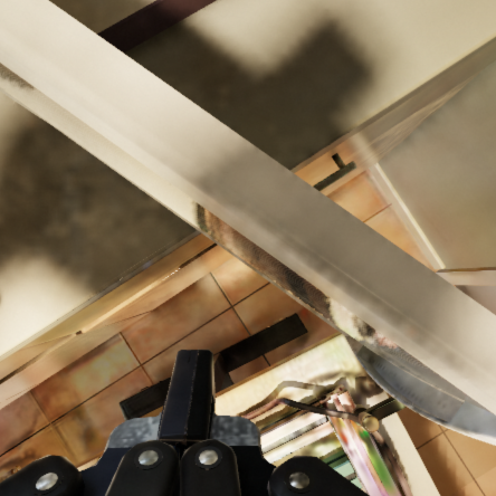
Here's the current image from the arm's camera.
Tell me how far into the scene the surface at column 404, row 327 sits, measured from the camera. [cm] Format: JSON
Answer: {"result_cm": 14.1}
Which way in the onboard image, up or down, gets the tool pointing at the surface at column 19, row 110? Format: JSON
Answer: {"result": "up"}
I need to center on the surface at column 48, row 269. Shift left or right? Format: JSON
Answer: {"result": "left"}
